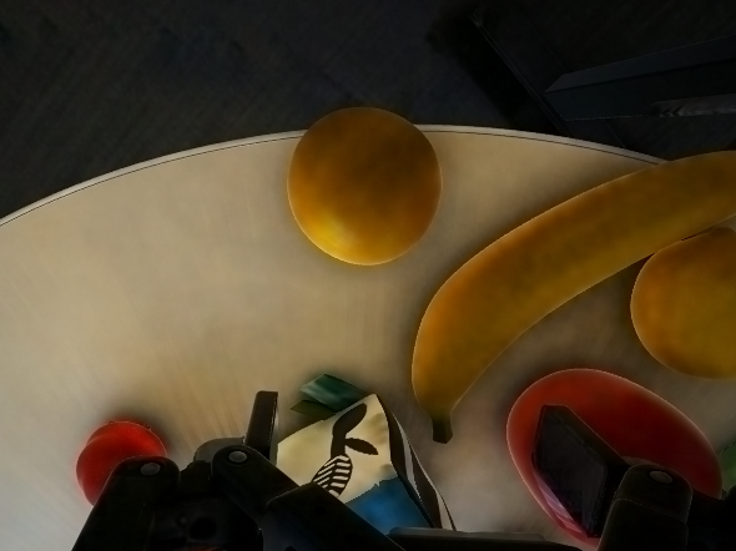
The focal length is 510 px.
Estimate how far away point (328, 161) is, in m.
0.182
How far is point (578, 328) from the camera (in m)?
0.257
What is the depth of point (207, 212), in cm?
24.2
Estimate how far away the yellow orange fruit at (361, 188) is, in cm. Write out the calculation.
Physical size: about 5.5 cm
Edges: (329, 254), (398, 116)
Size in the image = sqrt((398 - 329)^2 + (254 - 116)^2) = 154 px
Depth = focal length * physical size / size in the image = 510 * 5.5 / 154 = 18.2 cm
